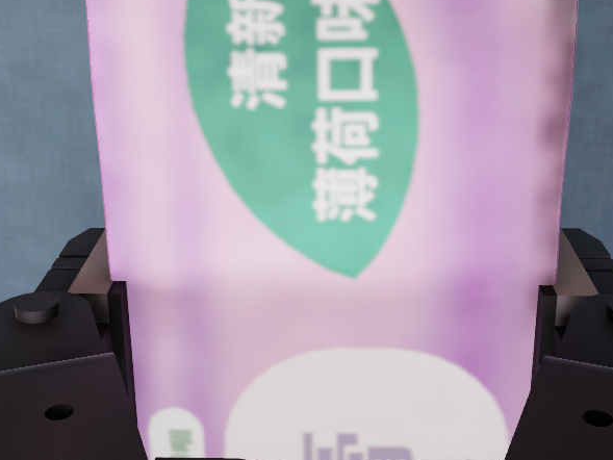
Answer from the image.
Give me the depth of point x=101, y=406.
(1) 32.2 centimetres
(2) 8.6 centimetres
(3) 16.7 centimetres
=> (2) 8.6 centimetres
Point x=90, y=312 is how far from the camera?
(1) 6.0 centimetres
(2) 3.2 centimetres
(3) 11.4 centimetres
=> (3) 11.4 centimetres
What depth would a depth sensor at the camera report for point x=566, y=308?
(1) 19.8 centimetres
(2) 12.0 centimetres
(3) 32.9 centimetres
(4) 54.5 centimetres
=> (2) 12.0 centimetres
